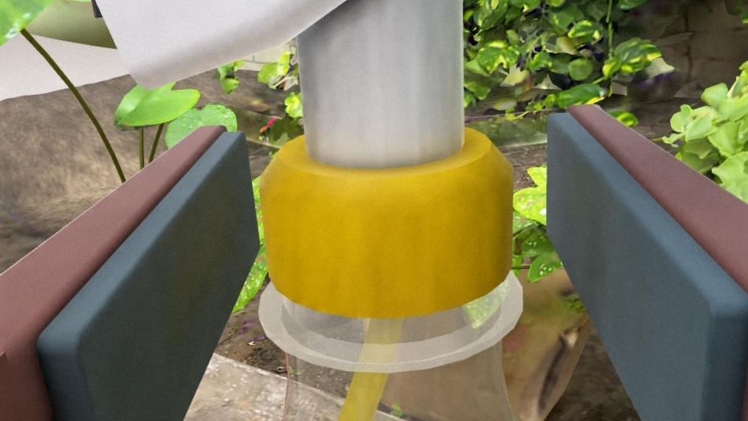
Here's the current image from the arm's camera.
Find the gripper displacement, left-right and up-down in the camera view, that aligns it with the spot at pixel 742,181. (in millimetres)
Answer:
Shift it 222 millimetres right and 112 millimetres down.
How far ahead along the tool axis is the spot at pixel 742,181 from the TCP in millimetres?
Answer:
Still 326 millimetres.
